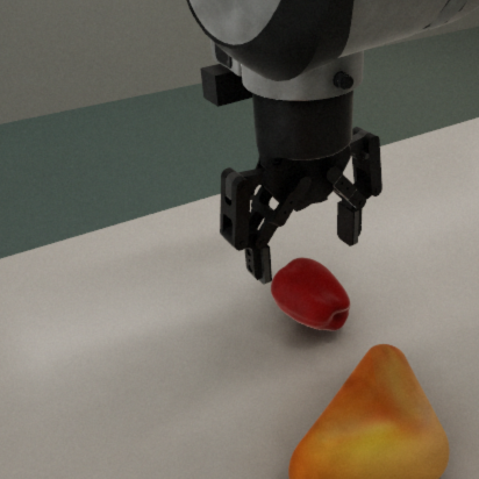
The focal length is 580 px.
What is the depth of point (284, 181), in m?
0.44
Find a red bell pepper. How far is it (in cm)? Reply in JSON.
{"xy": [312, 299], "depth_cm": 48.9}
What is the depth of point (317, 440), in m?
0.37
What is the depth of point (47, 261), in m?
0.63
